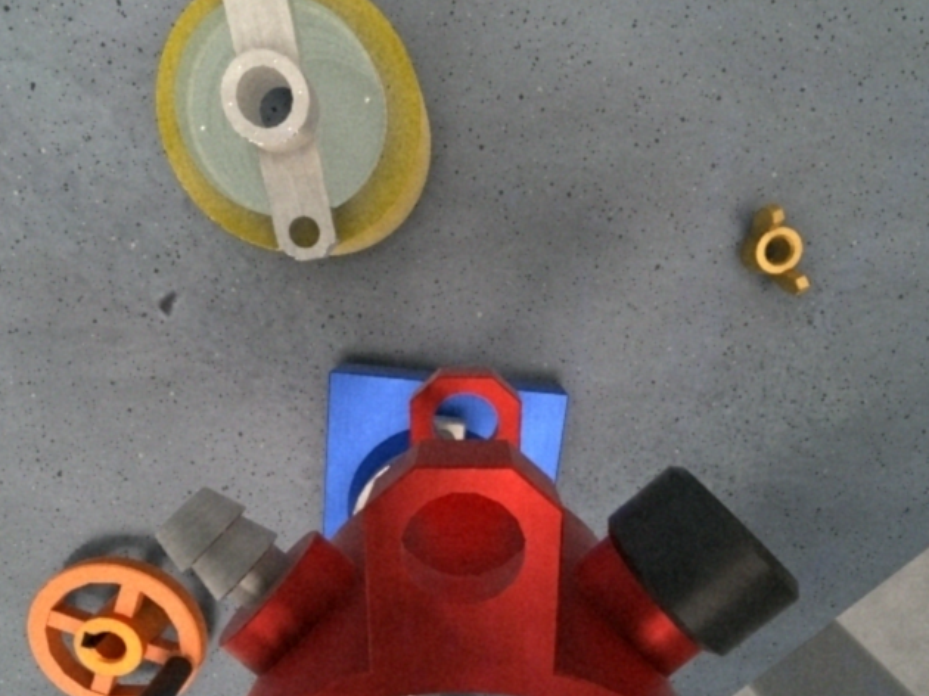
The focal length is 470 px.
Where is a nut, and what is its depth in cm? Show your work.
Location: (751, 255)
Edge pixels: (753, 223), (798, 294)
Size in pixels = √((798 - 753)² + (294 - 223)²) = 84 px
True size ≈ 4.1 cm
Distance = focal length × true size / size in pixels = 470 × 4.1 / 84 = 22.9 cm
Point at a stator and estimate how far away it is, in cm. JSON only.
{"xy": [481, 538], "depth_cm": 7.7}
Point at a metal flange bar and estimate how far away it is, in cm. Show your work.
Location: (261, 46)
Edge pixels: (200, 172), (350, 31)
Size in pixels = √((350 - 200)² + (172 - 31)²) = 206 px
True size ≈ 7.9 cm
Distance = focal length × true size / size in pixels = 470 × 7.9 / 206 = 18.0 cm
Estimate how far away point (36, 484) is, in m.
0.275
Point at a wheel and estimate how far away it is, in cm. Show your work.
Location: (149, 589)
Edge pixels: (45, 585), (190, 682)
Size in pixels = √((190 - 45)² + (682 - 585)²) = 174 px
True size ≈ 9.4 cm
Distance = focal length × true size / size in pixels = 470 × 9.4 / 174 = 25.4 cm
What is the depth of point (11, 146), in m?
0.238
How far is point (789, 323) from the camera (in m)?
0.253
